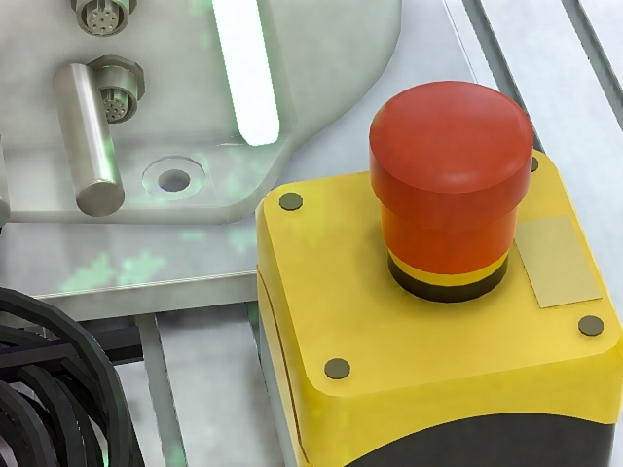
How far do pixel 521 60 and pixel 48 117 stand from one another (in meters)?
0.154

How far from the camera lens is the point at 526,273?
503 mm

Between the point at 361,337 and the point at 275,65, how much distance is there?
0.111 metres

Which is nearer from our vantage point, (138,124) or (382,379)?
(382,379)

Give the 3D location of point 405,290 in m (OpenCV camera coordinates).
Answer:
(0.022, 0.013, 0.500)

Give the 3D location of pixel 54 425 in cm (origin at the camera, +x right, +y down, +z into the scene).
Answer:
(-6.3, 4.7, 51.8)

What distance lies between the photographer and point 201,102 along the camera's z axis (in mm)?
577

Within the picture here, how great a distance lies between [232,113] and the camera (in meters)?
0.582

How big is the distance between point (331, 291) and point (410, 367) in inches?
1.18

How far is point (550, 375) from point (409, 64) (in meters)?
0.161

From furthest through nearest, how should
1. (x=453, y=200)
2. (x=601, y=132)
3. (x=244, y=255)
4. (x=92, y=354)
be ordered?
1. (x=601, y=132)
2. (x=244, y=255)
3. (x=92, y=354)
4. (x=453, y=200)

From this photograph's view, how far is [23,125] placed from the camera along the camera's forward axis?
580 mm

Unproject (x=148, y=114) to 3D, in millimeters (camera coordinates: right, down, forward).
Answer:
(-44, -33, 579)

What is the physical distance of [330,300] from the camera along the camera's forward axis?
19.63 inches

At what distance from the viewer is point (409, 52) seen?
2.052 feet

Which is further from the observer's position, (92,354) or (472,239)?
(92,354)

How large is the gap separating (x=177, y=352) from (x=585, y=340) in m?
0.128

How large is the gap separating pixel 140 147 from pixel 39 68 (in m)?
0.038

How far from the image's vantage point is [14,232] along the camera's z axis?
571 mm

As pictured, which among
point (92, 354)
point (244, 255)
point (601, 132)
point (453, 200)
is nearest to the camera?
point (453, 200)

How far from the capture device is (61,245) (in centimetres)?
56.8

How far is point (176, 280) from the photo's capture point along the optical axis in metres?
0.561

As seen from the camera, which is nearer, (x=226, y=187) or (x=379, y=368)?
(x=379, y=368)
